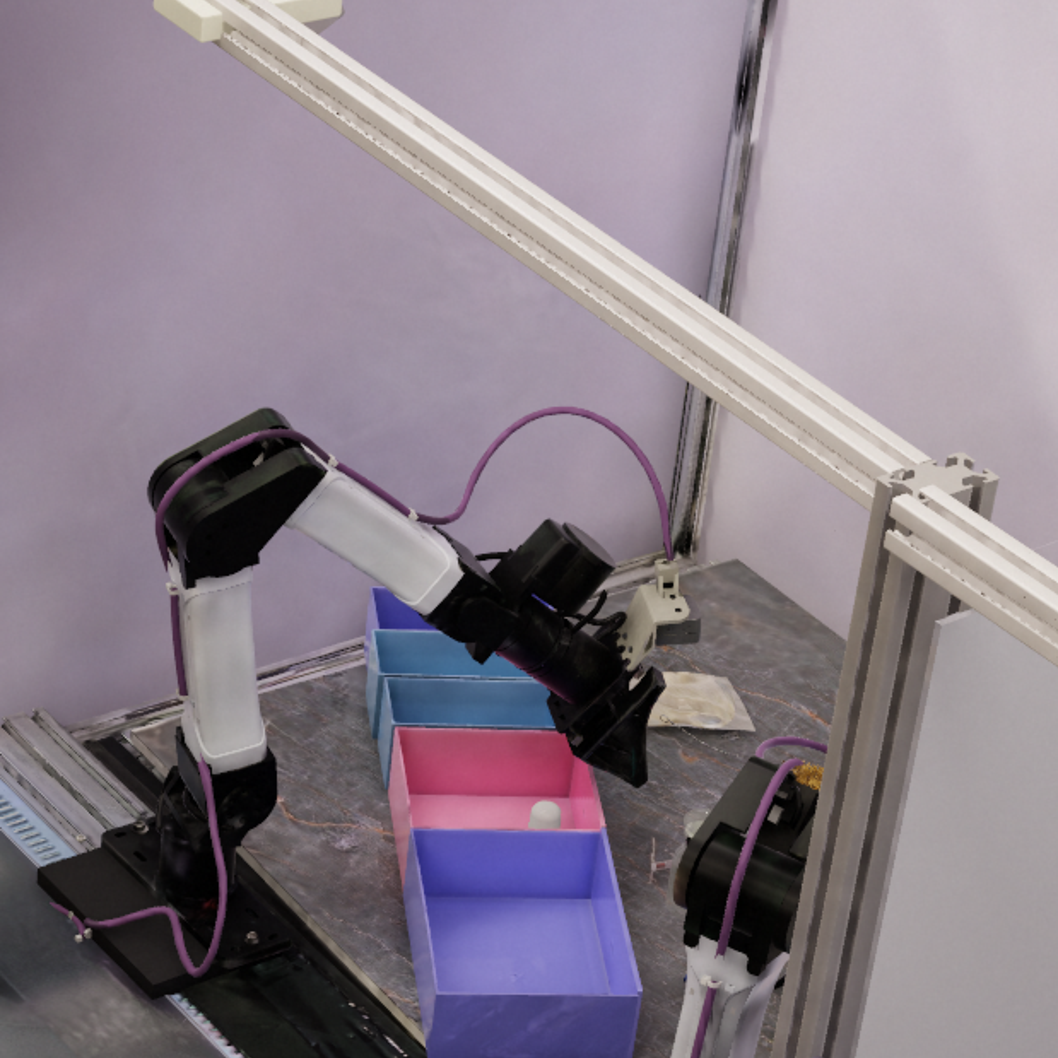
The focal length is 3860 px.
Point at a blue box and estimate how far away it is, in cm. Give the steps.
Location: (482, 940)
Edges: (410, 947), (632, 945)
Size in the image = √((632 − 410)² + (947 − 945)²) = 222 px
True size ≈ 18.7 cm
Depth = focal length × true size / size in the image = 3860 × 18.7 / 222 = 325.1 cm
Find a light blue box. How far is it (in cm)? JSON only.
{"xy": [510, 698], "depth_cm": 346.2}
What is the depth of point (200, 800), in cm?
314.1
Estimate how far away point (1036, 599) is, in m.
1.88
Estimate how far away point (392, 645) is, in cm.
350.6
